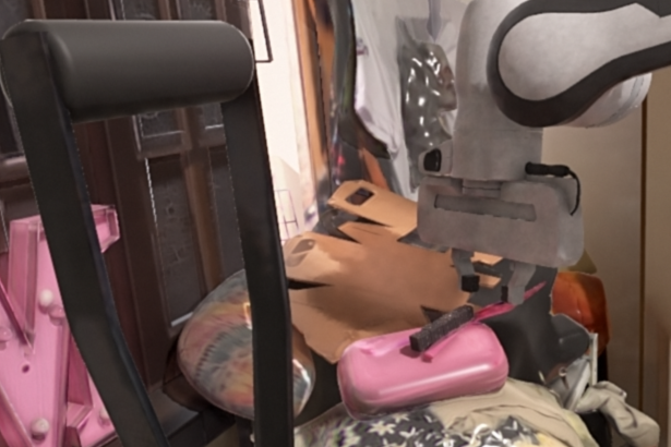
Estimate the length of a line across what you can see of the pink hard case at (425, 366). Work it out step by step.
Actual span ≈ 15.7 cm
Endpoints: (339, 385), (502, 351)
Span in pixels = √((502 - 339)² + (385 - 351)²) = 167 px
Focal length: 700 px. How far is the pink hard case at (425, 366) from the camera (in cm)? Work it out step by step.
Distance from the camera = focal length × actual span / span in pixels = 700 × 15.7 / 167 = 65.8 cm
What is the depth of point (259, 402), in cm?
35.2
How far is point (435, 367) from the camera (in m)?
0.636
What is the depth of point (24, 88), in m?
0.234
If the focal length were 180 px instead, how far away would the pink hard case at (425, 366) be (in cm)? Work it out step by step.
Distance from the camera = focal length × actual span / span in pixels = 180 × 15.7 / 167 = 16.9 cm
